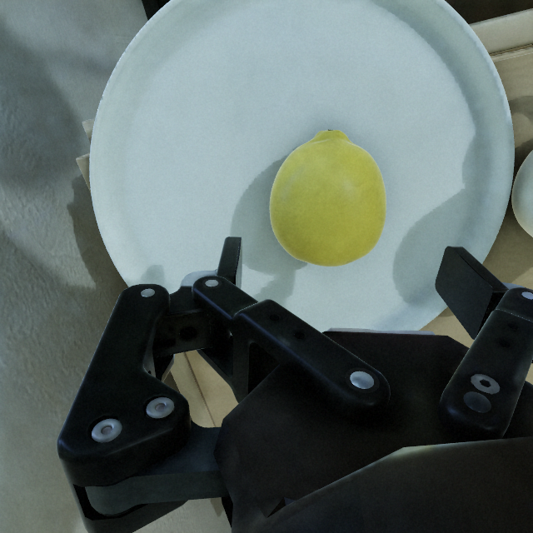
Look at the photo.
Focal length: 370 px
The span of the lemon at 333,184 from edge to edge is 3 inches.
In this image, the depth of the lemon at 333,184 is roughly 7 inches.
